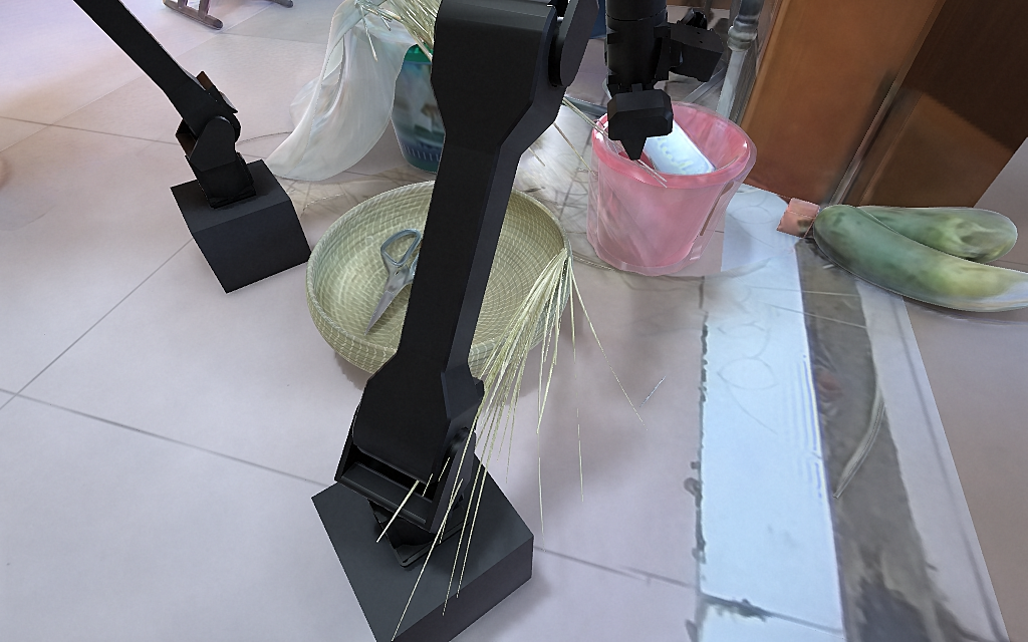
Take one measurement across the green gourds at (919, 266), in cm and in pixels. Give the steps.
True span ≈ 7.6 cm
Edge pixels: (908, 296), (927, 246)
Span in the image = √((927 - 908)² + (296 - 246)²) = 53 px
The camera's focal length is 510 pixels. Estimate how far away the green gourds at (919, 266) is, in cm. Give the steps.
Depth = focal length × true span / span in the image = 510 × 7.6 / 53 = 73.1 cm
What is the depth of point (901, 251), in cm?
75.0
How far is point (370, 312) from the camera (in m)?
0.721
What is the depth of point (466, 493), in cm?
45.3
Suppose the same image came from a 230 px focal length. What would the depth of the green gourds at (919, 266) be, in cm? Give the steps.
Depth = focal length × true span / span in the image = 230 × 7.6 / 53 = 33.0 cm
